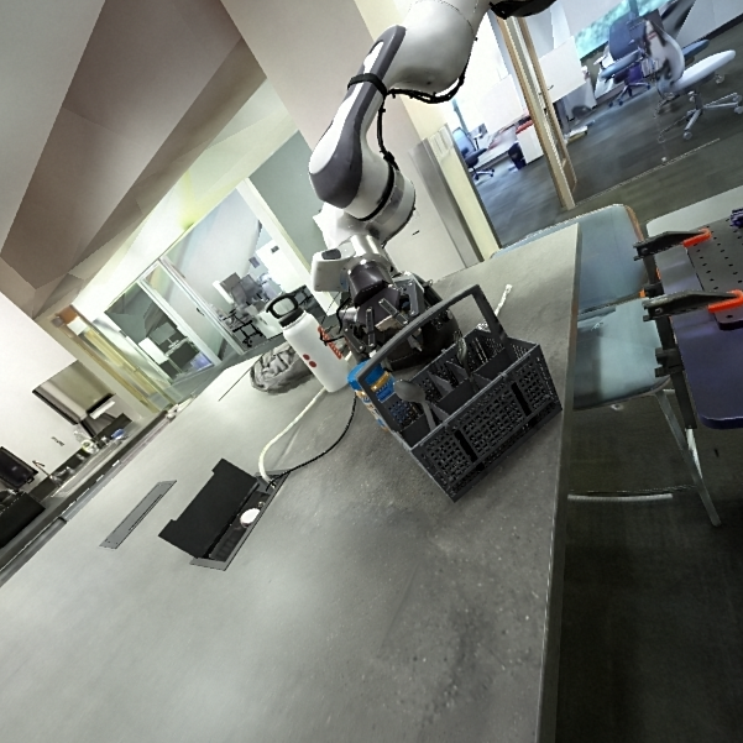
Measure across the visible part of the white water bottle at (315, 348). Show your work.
Actual size ≈ 21.0 cm
Edges: (294, 321), (344, 385)
Size in pixels = sqrt((344 - 294)^2 + (385 - 321)^2) = 81 px
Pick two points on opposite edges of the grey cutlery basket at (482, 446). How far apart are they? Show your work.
Actual size ≈ 22.7 cm
Edges: (409, 323), (517, 448)
Size in pixels = sqrt((517 - 409)^2 + (448 - 323)^2) = 165 px
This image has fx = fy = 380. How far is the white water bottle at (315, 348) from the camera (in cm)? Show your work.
Distance = focal length * actual size / size in pixels = 380 * 21.0 / 81 = 98.5 cm
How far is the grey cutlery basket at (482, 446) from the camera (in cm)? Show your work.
Distance = focal length * actual size / size in pixels = 380 * 22.7 / 165 = 52.3 cm
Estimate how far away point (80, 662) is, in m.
0.710
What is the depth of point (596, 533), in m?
1.347
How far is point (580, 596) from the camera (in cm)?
122.6
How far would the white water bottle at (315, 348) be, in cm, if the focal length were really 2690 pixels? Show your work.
Distance = focal length * actual size / size in pixels = 2690 * 21.0 / 81 = 697.4 cm
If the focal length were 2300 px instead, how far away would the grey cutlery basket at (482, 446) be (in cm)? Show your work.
Distance = focal length * actual size / size in pixels = 2300 * 22.7 / 165 = 316.4 cm
